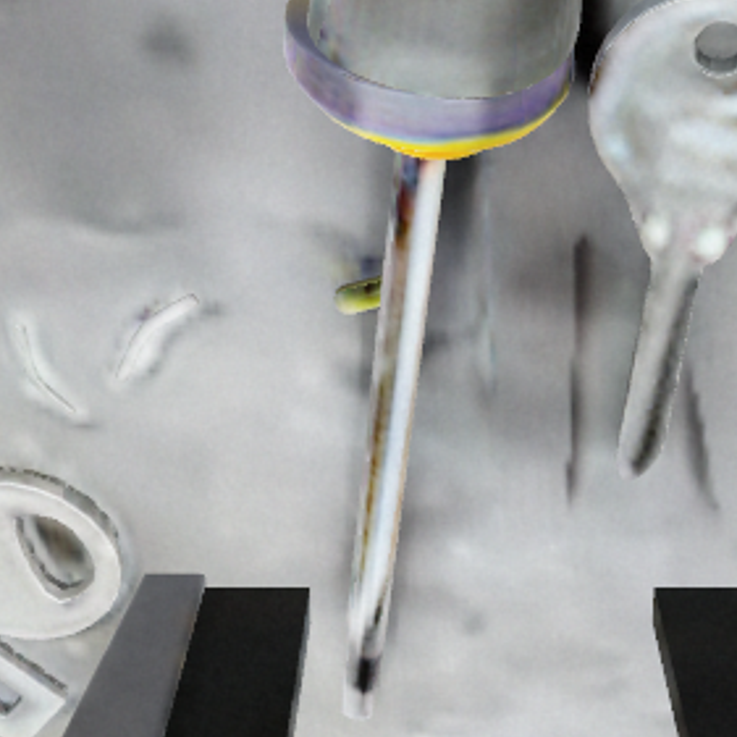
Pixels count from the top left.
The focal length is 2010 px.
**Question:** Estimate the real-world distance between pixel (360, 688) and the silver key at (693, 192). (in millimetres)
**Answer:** Close to 74 millimetres.

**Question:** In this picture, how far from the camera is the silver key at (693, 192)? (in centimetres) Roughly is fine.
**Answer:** 19 centimetres or so.

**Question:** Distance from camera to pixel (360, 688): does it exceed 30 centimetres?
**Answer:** No

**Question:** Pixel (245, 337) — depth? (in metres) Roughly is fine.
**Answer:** I'd say 0.21 metres.

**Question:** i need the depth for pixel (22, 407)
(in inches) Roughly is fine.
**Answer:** Maybe 9 inches.

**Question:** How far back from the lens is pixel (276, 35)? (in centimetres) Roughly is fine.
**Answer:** Depth: 19 centimetres.

